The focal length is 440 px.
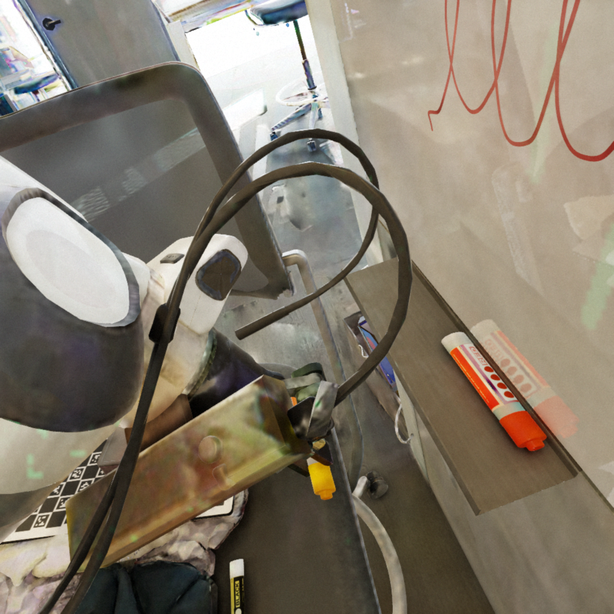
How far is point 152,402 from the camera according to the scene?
9.28 inches

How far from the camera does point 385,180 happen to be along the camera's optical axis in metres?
0.492

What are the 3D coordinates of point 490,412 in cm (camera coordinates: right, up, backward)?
(15.7, -9.0, -37.8)

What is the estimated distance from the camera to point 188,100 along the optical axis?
1.470 ft

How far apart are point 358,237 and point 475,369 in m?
1.741

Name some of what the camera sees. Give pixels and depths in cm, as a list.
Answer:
- red marker [509, 404]: 36.1 cm

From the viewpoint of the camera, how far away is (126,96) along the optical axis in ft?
1.516

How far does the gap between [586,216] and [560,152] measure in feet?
0.107

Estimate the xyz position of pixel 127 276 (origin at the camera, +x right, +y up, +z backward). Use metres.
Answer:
(-0.071, 0.012, -0.174)

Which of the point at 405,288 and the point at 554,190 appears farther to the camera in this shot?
the point at 554,190

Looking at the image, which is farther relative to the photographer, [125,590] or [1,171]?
[125,590]

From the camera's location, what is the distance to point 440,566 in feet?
3.540

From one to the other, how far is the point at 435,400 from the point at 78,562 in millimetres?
304

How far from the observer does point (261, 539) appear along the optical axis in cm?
49.8

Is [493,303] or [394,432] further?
[394,432]

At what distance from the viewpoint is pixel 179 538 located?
499mm

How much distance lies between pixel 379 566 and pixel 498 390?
945 mm

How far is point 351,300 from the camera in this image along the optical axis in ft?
5.925
